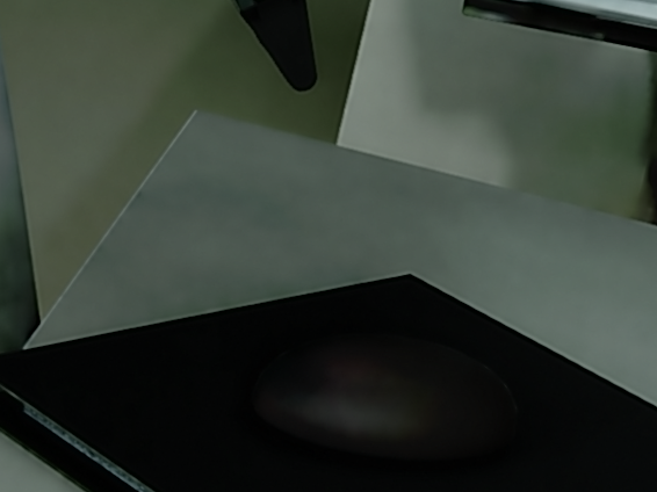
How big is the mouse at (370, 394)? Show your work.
True span ≈ 9.4 cm
Opposite edges: (256, 382), (516, 411)
Apparent span = sqrt((516 - 256)^2 + (411 - 382)^2) = 262 px
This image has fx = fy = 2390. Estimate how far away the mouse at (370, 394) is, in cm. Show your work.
Depth = focal length * true span / apparent span = 2390 * 9.4 / 262 = 85.7 cm
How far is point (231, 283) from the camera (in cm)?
104.1
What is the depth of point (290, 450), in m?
0.83
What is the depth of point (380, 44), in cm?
270.6
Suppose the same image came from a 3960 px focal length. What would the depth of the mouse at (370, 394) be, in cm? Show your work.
Depth = focal length * true span / apparent span = 3960 * 9.4 / 262 = 142.1 cm
